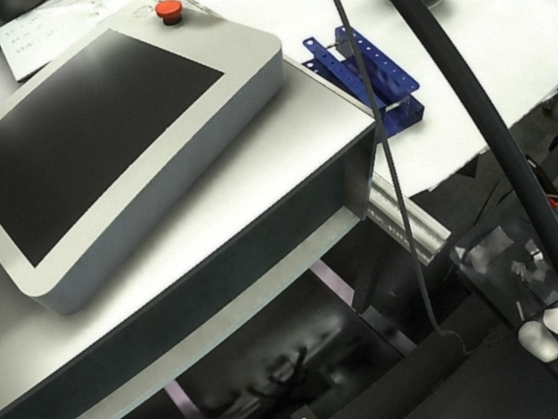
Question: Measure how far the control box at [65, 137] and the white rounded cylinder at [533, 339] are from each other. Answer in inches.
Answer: 23.4

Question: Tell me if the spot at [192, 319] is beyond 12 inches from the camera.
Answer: Yes.

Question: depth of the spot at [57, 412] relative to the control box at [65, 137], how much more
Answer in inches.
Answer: 2.1

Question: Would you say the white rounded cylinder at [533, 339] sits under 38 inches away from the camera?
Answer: Yes.

